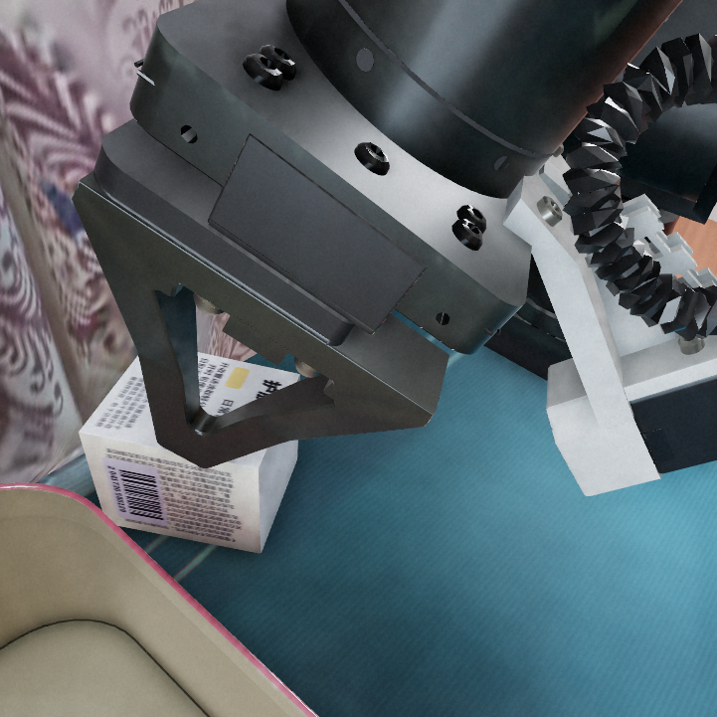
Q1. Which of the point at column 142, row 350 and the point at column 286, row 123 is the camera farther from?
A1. I'd go with the point at column 142, row 350.

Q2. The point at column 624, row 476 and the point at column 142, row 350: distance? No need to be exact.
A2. Best guess: 5 in.

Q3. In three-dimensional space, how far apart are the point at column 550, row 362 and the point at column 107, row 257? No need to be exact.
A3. The distance is about 9 in.

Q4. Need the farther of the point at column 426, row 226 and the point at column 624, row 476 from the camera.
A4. The point at column 624, row 476 sits farther back.

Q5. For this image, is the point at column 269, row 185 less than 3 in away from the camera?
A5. No.

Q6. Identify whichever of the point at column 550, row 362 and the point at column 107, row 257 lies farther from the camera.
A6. The point at column 550, row 362 is further away.

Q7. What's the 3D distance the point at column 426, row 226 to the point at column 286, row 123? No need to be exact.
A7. roughly 1 in

